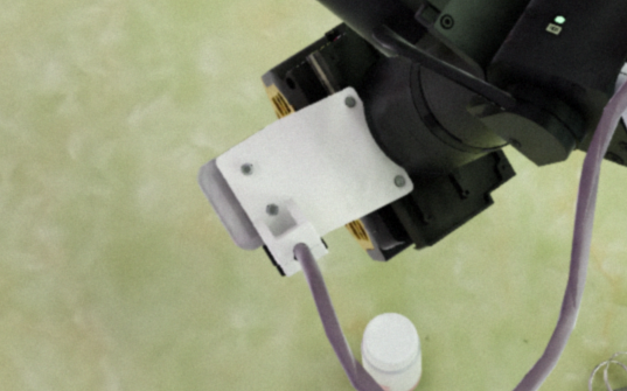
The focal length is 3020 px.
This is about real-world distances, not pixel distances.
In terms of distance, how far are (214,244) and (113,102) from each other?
0.093m

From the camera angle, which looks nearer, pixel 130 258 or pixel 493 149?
pixel 493 149

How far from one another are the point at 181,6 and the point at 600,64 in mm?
451

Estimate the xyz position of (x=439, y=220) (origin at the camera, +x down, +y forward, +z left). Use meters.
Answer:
(0.011, 1.302, -0.054)

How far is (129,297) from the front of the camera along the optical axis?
148.0cm

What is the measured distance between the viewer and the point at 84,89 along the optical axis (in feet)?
4.994

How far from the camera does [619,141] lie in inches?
45.18

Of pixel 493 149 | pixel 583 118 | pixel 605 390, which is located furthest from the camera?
pixel 605 390

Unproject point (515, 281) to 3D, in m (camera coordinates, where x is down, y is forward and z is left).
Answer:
(0.042, 1.473, -0.098)

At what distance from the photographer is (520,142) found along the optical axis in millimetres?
1165

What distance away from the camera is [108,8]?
1538 millimetres

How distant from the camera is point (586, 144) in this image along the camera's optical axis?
3.833 feet

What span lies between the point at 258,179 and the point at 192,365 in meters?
0.218

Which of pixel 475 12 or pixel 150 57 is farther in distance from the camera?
pixel 150 57

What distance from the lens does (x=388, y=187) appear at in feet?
4.208

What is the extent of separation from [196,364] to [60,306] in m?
0.074

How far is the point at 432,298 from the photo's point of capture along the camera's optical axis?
4.830ft

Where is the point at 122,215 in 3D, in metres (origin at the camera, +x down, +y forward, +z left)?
(0.010, 1.496, 0.095)

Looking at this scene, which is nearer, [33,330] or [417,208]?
[417,208]

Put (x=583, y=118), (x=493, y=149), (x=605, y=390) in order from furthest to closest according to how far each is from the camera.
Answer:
(x=605, y=390) > (x=493, y=149) > (x=583, y=118)

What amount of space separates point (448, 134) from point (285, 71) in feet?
0.347

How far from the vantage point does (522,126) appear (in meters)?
1.149

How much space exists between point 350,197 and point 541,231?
0.230 m
